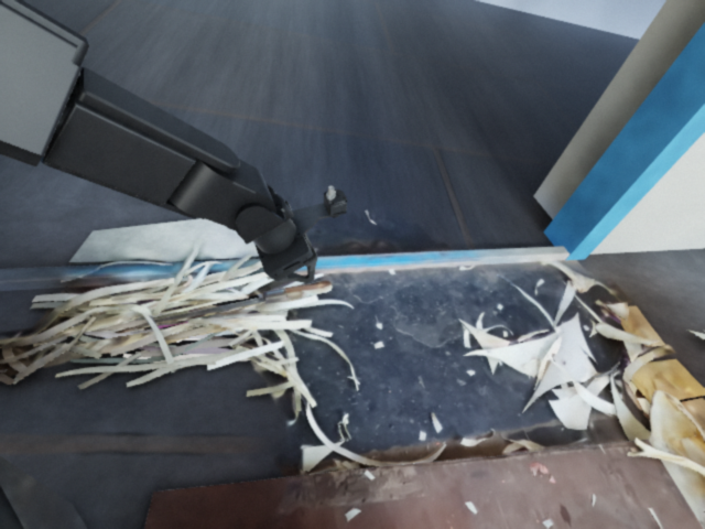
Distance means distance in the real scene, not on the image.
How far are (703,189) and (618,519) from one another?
73.2cm

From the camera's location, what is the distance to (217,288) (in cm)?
63.7

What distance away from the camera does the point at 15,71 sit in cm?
26.3

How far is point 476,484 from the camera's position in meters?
0.512

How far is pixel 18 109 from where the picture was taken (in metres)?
0.272

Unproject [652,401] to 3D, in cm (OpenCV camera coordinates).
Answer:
(51.5, 23.5, 66.9)

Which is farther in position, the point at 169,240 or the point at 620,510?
the point at 169,240

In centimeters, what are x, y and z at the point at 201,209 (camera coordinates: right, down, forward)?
(-15.9, -5.7, 41.0)

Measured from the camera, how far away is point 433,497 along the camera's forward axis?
0.491 metres

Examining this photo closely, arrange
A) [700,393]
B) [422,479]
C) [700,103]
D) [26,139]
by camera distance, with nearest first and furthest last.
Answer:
[26,139] → [422,479] → [700,103] → [700,393]

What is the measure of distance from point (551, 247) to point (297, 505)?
2.478 ft

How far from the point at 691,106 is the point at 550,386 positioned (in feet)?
1.724

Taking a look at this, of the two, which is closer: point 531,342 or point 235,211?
point 235,211

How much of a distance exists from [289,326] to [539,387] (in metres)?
0.429

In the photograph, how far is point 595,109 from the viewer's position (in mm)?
886

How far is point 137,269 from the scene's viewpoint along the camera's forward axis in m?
0.631

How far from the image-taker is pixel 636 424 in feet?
2.102
